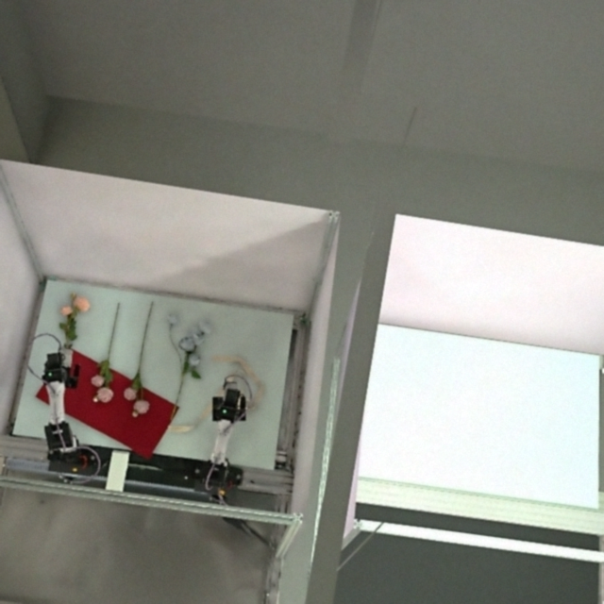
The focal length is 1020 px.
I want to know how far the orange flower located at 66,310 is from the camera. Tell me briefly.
4.46 m.

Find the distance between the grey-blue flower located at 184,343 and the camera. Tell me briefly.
Roughly 4.38 m from the viewpoint.

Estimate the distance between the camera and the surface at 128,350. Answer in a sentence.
Its depth is about 4.46 m.

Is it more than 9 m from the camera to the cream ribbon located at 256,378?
nope

